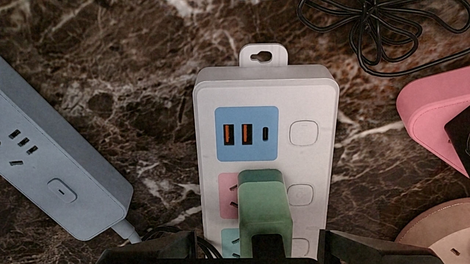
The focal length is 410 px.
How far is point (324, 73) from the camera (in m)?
0.22
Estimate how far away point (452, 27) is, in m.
0.22
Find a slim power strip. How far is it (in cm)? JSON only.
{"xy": [28, 133], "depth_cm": 22.7}
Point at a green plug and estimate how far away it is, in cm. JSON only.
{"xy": [261, 238], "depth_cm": 19.4}
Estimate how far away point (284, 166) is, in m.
0.23
